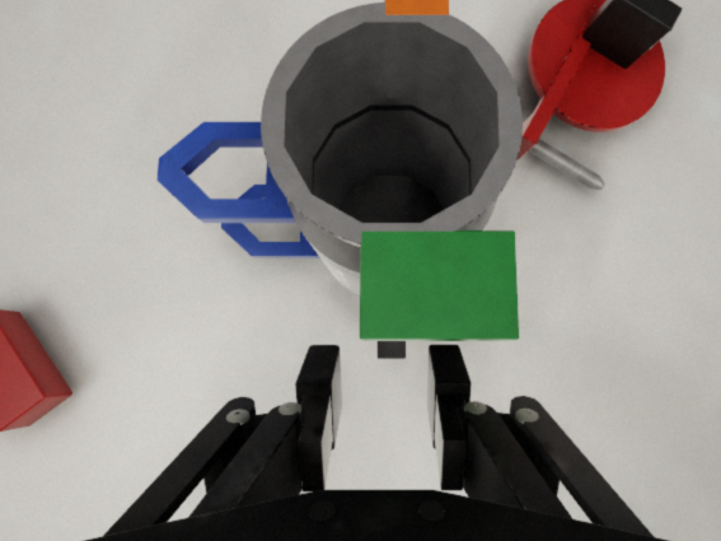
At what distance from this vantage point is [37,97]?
21.5 cm

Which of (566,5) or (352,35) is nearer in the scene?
(352,35)

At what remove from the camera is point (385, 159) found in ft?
0.576

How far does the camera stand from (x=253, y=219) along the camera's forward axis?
12.7 centimetres

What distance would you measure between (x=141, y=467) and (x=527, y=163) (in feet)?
0.621

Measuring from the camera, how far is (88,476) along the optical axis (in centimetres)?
18.8

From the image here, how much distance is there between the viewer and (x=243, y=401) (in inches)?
4.10

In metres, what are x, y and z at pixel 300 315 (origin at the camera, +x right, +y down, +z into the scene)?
(-0.023, 0.017, 0.193)

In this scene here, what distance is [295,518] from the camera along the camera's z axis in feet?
0.233

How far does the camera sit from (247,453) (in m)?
0.089

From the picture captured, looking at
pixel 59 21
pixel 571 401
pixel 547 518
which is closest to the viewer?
pixel 547 518

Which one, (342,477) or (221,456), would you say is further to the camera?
(342,477)

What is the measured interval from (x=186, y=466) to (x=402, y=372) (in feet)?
0.361

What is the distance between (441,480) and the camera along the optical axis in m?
0.098

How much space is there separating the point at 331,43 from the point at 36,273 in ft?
0.535

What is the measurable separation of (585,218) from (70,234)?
8.10 inches

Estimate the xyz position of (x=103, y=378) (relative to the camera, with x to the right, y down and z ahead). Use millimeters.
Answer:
(-97, 41, 194)
